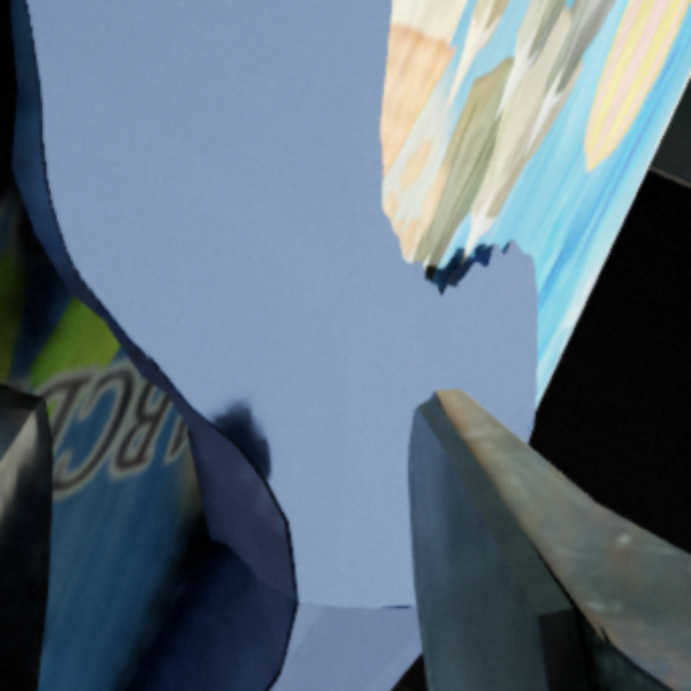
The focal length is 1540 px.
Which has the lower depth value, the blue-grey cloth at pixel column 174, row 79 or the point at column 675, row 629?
The point at column 675, row 629 is nearer the lens.

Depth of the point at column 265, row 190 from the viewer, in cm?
Its depth is about 15.5 cm.

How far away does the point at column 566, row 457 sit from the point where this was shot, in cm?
It's about 143.8 cm away.

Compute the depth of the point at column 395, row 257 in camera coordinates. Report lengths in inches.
Approximately 8.5 in.

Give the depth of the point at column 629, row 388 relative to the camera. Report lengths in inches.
Roughly 58.0 in.

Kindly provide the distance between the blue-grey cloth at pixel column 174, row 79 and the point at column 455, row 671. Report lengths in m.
Best guess: 0.055 m.

